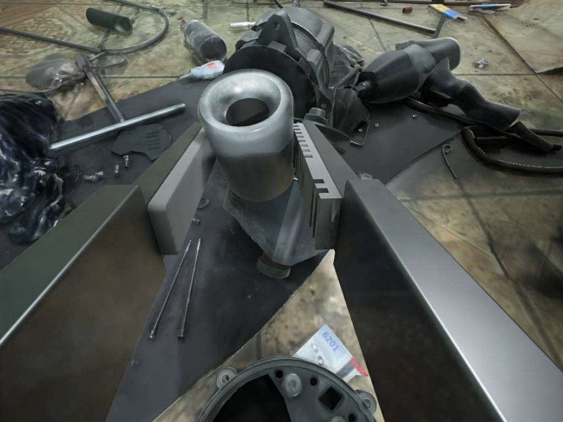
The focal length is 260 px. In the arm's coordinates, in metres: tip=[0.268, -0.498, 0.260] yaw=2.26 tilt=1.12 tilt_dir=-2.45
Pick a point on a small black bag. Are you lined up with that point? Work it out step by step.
Small black bag: pixel (59, 182)
Spot straight below the gripper: (263, 294)
Gap right in the image ≈ -0.243 m
Gap up in the image ≈ 0.136 m
Image right, in the arm's axes = (cos(yaw), sin(yaw)) = (cos(2.26), sin(2.26)) = (-0.636, 0.772)
Image up, in the arm's axes = (-sin(yaw), cos(yaw)) = (-0.772, -0.636)
Move = gap right · image right + gap up · image up = -0.243 · (-0.636, 0.772) + 0.136 · (-0.772, -0.636) = (0.050, -0.274) m
New position = tip + move = (0.268, -0.498) + (0.050, -0.274) = (0.318, -0.772) m
Distance to move = √(0.050² + (-0.274)²) = 0.279 m
Lined up (within 0.02 m)? 0.279 ≥ 0.02, so no
